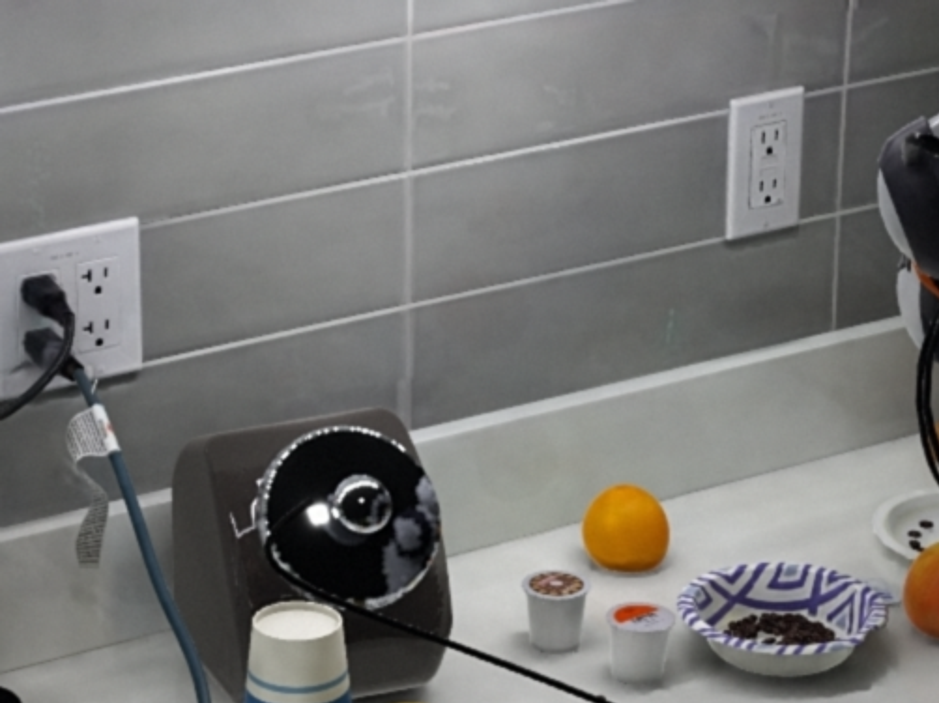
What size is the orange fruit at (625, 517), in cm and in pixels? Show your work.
Actual size ≈ 6.5 cm
Edges: (625, 484), (625, 571)
Size in pixels = 571 − 484 = 87 px
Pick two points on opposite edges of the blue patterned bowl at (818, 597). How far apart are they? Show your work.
Actual size ≈ 14.7 cm
Edges: (683, 619), (888, 619)
Size in pixels = 888 − 683 = 205 px
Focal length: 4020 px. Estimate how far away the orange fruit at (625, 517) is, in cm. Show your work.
Distance from the camera = focal length × actual size ÷ size in pixels = 4020 × 6.5 ÷ 87 = 300.3 cm
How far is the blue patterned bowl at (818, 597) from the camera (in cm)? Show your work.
Distance from the camera = focal length × actual size ÷ size in pixels = 4020 × 14.7 ÷ 205 = 288.3 cm
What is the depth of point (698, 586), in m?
2.921
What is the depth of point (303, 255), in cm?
289.6
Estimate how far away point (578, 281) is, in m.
3.049
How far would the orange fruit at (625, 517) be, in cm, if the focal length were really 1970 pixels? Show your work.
Distance from the camera = focal length × actual size ÷ size in pixels = 1970 × 6.5 ÷ 87 = 147.2 cm
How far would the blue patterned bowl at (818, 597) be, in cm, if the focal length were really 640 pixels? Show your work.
Distance from the camera = focal length × actual size ÷ size in pixels = 640 × 14.7 ÷ 205 = 45.9 cm
